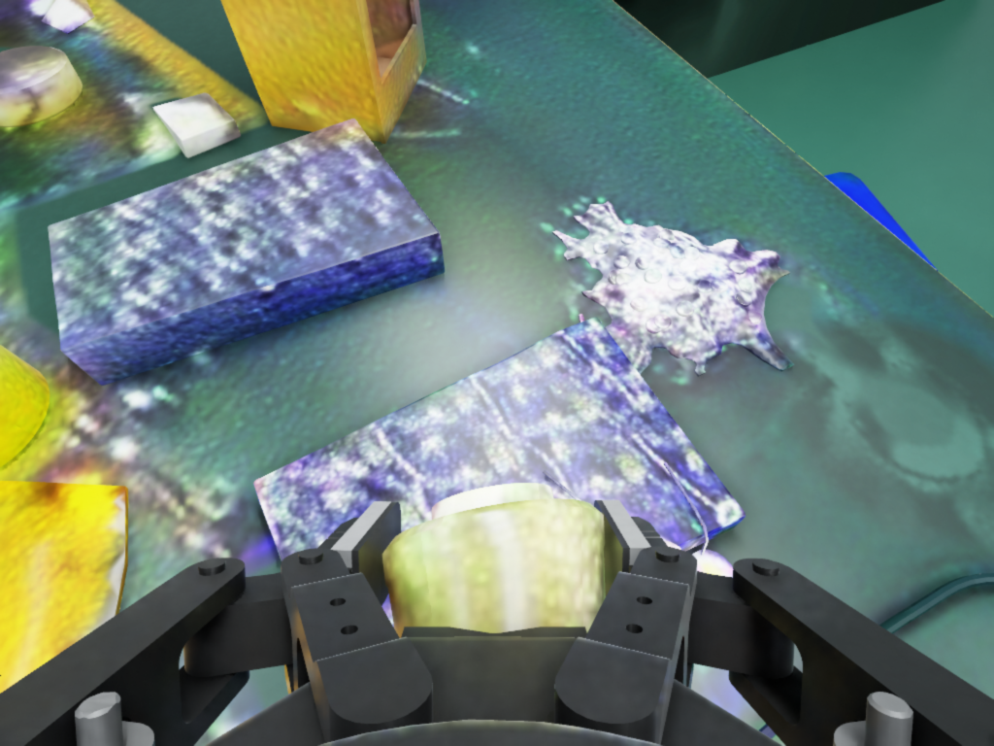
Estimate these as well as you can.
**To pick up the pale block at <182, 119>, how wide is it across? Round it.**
5 centimetres

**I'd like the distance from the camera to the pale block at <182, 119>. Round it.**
44 centimetres

